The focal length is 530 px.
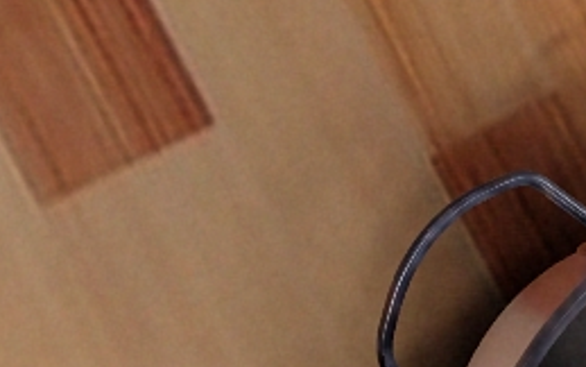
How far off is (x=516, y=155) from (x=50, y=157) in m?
0.08

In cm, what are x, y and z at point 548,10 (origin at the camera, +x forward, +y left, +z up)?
(9.5, -5.1, 3.5)

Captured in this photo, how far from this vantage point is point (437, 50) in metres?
0.10

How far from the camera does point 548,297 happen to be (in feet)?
0.25

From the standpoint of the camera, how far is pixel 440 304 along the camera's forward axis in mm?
93

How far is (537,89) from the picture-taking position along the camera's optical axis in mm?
95

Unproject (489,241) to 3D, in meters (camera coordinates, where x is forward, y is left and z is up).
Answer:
(0.093, -0.037, -0.011)

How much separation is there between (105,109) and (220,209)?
2.5 centimetres

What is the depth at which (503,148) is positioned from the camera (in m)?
0.09

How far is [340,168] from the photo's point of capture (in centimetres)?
9.4

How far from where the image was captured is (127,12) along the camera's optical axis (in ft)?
0.31

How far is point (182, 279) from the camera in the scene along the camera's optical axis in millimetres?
93

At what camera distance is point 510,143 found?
94 millimetres

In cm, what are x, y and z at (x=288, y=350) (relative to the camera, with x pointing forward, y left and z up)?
(9.3, -0.1, -2.7)
